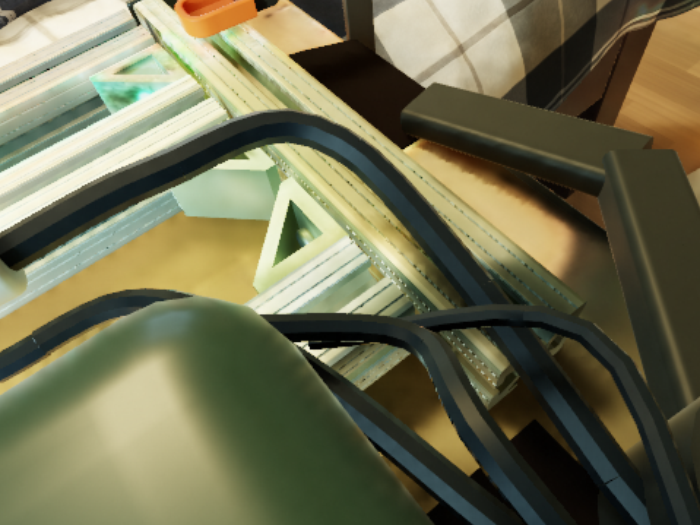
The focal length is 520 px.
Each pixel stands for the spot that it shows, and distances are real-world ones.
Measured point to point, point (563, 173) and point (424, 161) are 6.8 cm apart.
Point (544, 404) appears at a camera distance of 14.3 cm.
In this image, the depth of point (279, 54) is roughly 24.8 cm.
